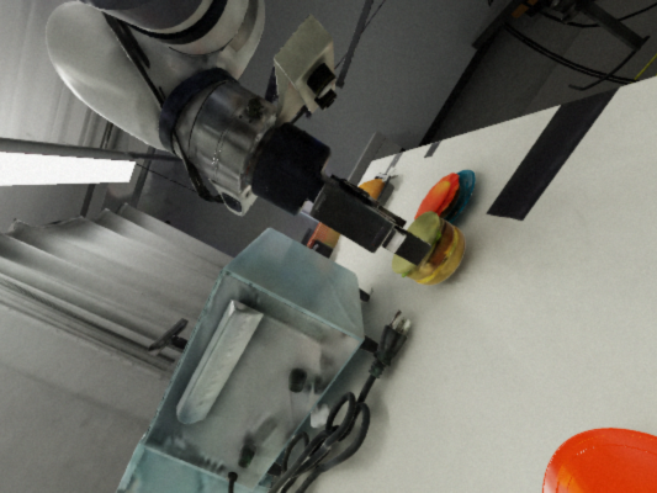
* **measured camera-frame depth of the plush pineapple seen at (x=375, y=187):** 24.9 in
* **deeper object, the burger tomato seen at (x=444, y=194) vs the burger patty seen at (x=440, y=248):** the burger tomato
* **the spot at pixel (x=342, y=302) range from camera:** 13.3 in
